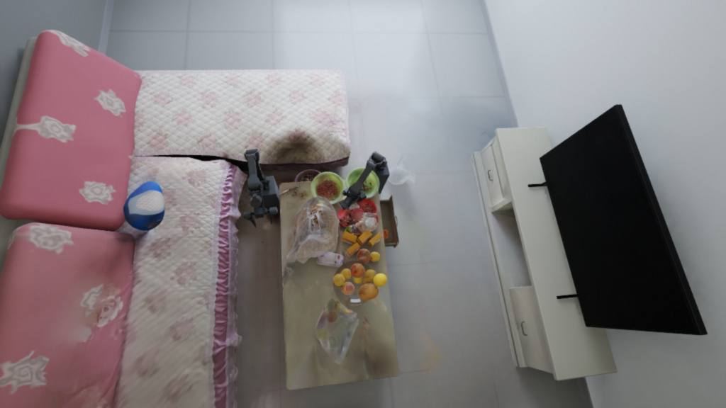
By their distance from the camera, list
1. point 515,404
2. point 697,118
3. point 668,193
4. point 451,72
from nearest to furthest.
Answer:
point 697,118
point 668,193
point 515,404
point 451,72

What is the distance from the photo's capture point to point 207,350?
2.00 m

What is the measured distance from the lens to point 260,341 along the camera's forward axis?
2438 millimetres

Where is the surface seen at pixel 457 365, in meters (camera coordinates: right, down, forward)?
(0.729, 1.248, 2.533)

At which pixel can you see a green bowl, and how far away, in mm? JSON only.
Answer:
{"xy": [329, 175], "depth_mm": 2339}

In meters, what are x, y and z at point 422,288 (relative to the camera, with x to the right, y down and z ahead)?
(0.488, 0.691, 2.682)

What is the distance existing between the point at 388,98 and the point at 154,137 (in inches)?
79.29

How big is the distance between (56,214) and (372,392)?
231.3 centimetres

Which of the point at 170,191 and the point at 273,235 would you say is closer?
the point at 170,191

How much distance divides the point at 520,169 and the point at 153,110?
2.80m

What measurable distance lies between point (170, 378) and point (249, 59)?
271.3 centimetres

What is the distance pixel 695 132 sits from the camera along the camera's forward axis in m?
1.69

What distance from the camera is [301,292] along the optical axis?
84.25 inches

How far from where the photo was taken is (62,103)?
2.01 m

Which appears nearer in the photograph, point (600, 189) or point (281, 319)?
point (600, 189)

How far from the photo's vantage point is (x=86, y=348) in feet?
5.90

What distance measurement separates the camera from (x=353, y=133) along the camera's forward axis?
9.972ft

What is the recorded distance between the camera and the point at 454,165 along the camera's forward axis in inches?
120.20
